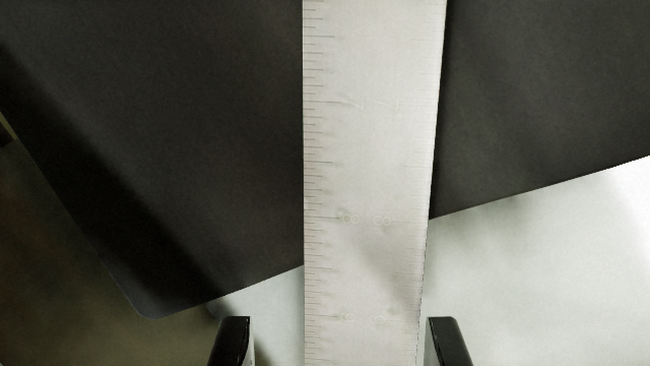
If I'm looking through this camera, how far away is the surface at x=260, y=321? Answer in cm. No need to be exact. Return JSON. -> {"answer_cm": 20}
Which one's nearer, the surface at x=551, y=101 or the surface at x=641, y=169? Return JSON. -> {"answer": "surface at x=551, y=101"}
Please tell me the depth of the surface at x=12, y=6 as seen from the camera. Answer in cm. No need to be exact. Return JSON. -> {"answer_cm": 13}
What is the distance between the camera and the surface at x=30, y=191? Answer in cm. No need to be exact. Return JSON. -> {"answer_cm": 16}
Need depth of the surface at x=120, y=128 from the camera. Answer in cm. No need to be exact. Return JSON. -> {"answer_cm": 14}
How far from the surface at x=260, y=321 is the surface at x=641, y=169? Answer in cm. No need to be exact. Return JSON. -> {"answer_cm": 11}
